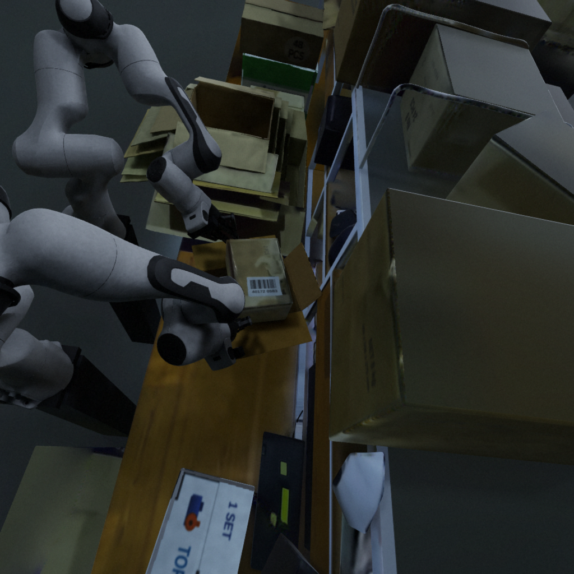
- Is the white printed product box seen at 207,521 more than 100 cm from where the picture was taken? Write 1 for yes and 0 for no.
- 0
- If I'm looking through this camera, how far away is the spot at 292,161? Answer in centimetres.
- The camera is 177.2 cm from the spot at 292,161.
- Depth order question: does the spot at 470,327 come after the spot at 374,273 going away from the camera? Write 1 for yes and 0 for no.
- 0
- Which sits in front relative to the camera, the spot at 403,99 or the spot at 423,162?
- the spot at 423,162
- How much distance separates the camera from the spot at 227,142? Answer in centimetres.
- Approximately 124.7 cm.
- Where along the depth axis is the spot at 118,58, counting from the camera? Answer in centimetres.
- Maybe 88.8 cm.
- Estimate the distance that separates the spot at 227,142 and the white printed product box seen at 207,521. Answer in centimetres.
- Just about 116.4 cm.
